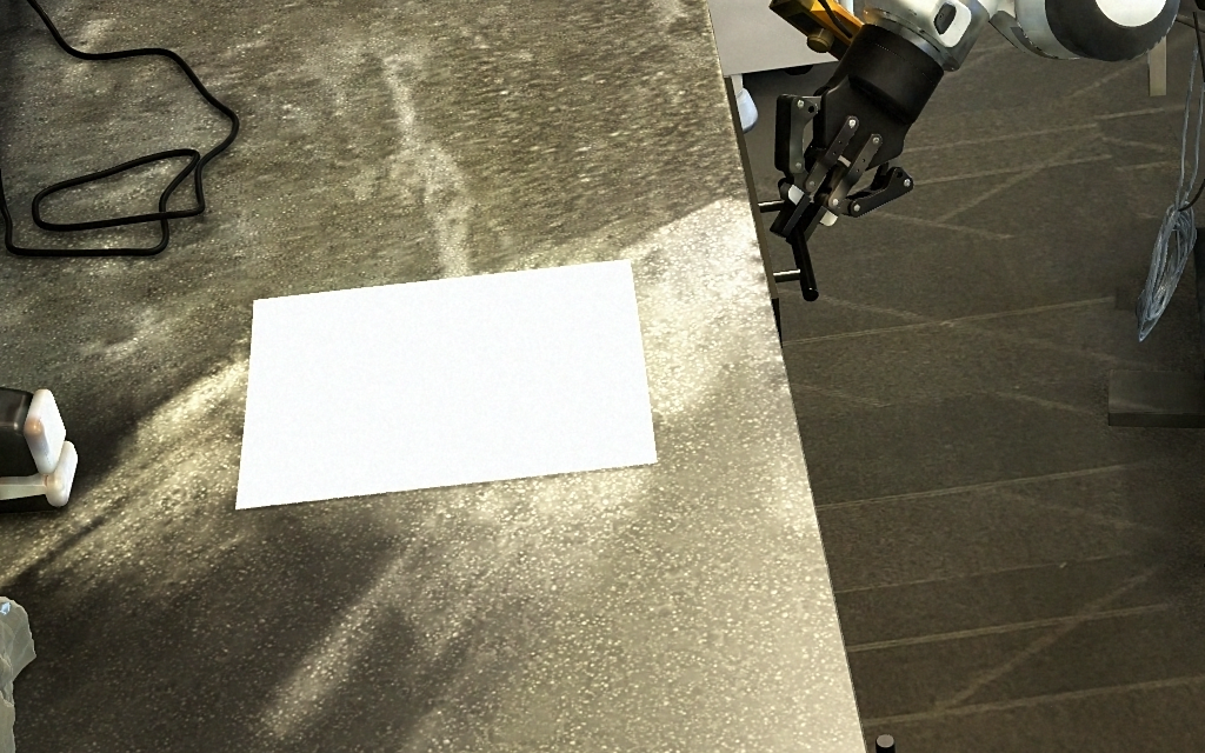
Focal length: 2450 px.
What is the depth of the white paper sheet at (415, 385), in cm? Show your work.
Physical span ≈ 26.5 cm
Edges: (246, 404), (643, 360)
Span in pixels = √((643 - 246)² + (404 - 360)²) = 399 px
Distance from the camera = focal length · physical span / span in pixels = 2450 · 26.5 / 399 = 162.7 cm
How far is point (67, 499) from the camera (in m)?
1.558
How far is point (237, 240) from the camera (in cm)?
178.4
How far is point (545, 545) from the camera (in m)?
1.489
